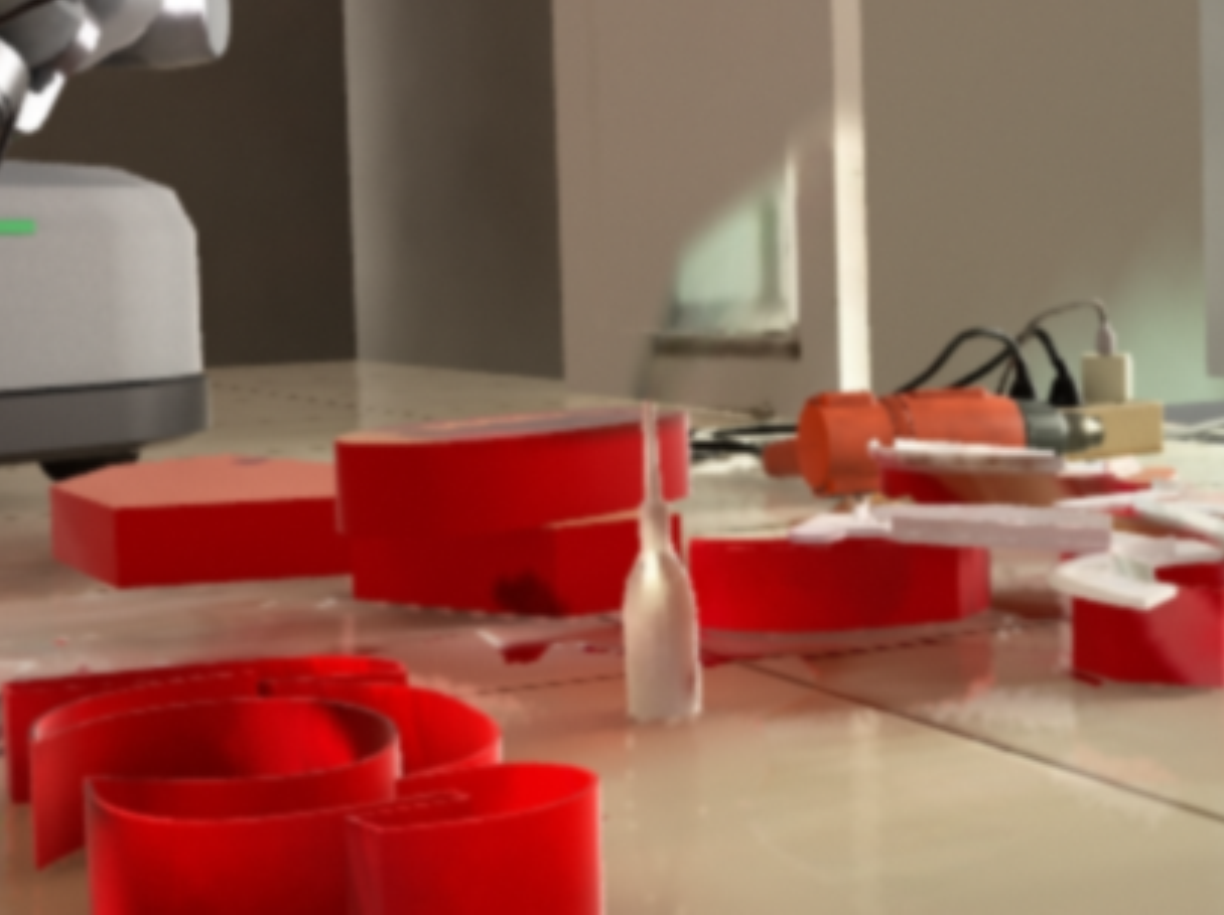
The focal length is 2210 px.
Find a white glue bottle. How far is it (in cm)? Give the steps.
Location: (651, 614)
Edge pixels: (647, 402), (665, 718)
Size in the image = √((665 − 647)² + (718 − 402)²) = 317 px
True size ≈ 12.4 cm
Distance = focal length × true size ÷ size in the image = 2210 × 12.4 ÷ 317 = 86.4 cm
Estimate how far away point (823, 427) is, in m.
1.57
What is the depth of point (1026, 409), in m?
1.63
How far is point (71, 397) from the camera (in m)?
1.60
